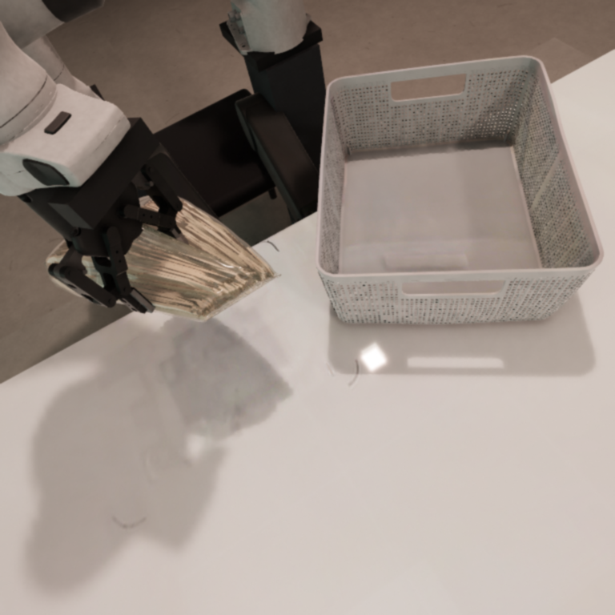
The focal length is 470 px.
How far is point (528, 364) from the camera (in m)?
0.562
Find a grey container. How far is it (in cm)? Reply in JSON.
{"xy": [432, 207], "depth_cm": 69.9}
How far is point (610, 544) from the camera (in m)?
0.460
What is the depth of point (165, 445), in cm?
58.5
